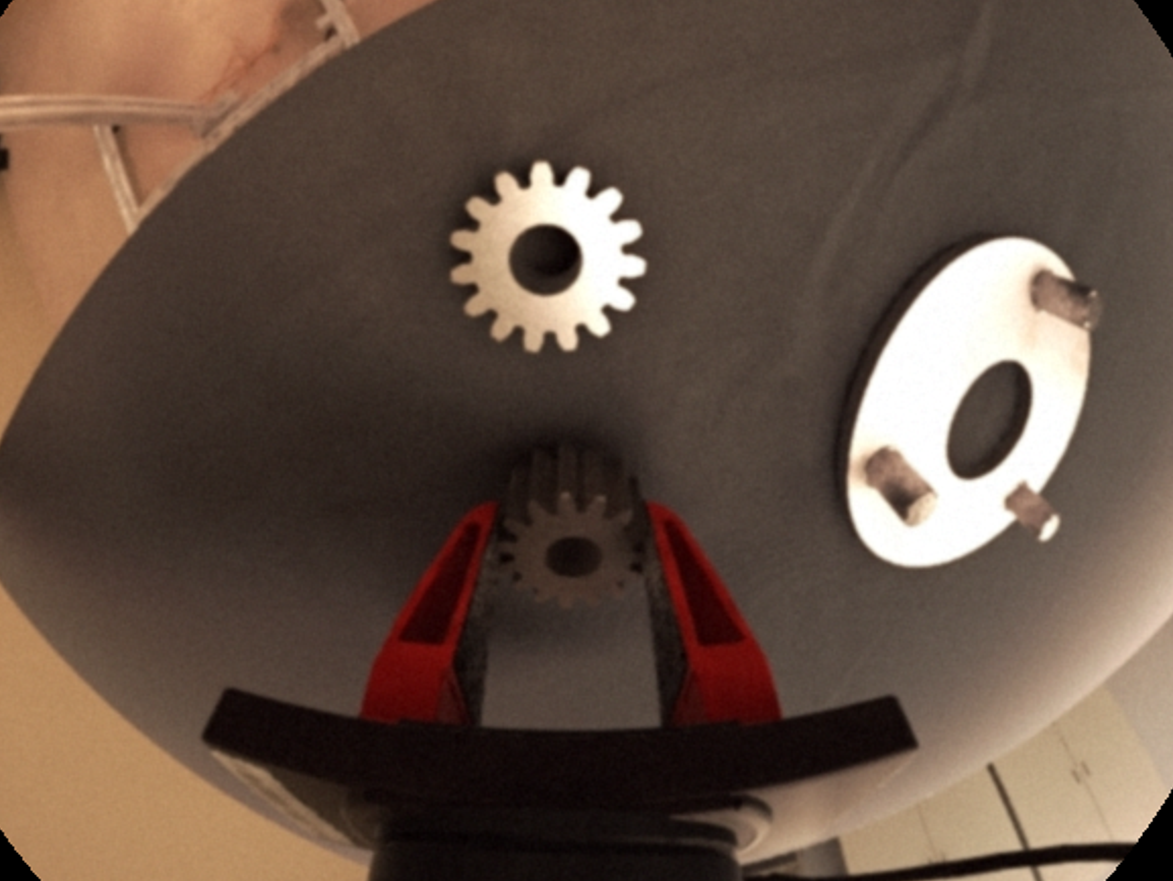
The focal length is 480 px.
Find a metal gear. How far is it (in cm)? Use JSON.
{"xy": [556, 509], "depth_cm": 11.9}
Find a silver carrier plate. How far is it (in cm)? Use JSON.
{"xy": [950, 334], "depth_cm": 11.9}
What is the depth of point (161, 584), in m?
0.187
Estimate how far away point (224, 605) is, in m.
0.189
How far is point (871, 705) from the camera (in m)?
0.054
